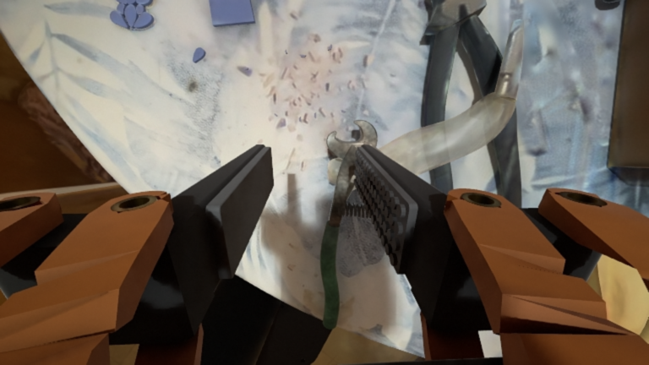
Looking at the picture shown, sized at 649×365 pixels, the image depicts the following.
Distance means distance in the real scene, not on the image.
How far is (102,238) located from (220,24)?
217 millimetres

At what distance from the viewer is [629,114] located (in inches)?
6.34

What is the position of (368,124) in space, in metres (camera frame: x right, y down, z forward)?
(0.030, -0.040, 0.154)

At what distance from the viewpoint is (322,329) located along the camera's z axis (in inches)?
23.23

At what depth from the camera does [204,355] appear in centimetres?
30.1

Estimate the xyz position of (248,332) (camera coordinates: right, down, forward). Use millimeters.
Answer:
(-128, 255, 375)

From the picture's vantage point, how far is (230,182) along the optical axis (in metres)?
0.06

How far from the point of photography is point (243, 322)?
379mm

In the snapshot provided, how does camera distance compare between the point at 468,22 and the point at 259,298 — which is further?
the point at 259,298

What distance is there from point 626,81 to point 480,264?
259 millimetres

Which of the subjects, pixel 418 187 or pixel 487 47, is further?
pixel 487 47

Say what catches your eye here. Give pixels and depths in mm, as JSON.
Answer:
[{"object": "glass cutter", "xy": [450, 144], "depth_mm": 153}, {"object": "green handled pliers", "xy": [330, 322], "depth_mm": 196}]

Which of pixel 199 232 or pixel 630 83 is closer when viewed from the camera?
pixel 199 232

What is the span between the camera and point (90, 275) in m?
0.02

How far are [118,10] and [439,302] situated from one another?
0.30m

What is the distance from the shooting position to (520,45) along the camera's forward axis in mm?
140

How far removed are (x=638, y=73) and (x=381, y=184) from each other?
23.6 centimetres

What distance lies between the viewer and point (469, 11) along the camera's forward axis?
0.495 feet
